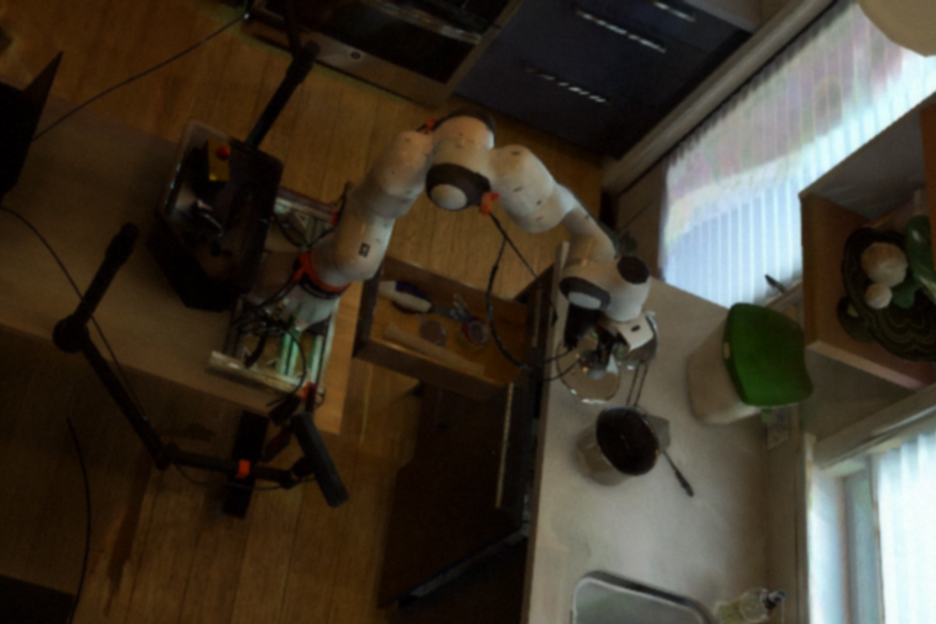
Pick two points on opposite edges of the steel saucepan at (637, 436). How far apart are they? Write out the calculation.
Physical size ≈ 16.2 cm
Opposite edges: (605, 408), (658, 455)
Size in pixels = √((658 - 605)² + (455 - 408)²) = 71 px
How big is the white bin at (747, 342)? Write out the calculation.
Physical size ≈ 28.4 cm
Opposite edges: (687, 364), (803, 360)
Size in pixels = √((803 - 687)² + (364 - 360)²) = 116 px
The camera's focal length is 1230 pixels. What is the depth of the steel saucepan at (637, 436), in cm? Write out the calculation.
Distance = focal length × physical size / size in pixels = 1230 × 16.2 / 71 = 280.6 cm
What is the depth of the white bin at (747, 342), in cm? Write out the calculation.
Distance = focal length × physical size / size in pixels = 1230 × 28.4 / 116 = 301.1 cm
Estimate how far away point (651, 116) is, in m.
4.291
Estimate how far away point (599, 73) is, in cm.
413.8
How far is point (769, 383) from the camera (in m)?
2.880
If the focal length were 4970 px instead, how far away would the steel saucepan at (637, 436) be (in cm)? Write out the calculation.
Distance = focal length × physical size / size in pixels = 4970 × 16.2 / 71 = 1134.0 cm
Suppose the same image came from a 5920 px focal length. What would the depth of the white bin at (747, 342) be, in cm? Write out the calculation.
Distance = focal length × physical size / size in pixels = 5920 × 28.4 / 116 = 1449.4 cm
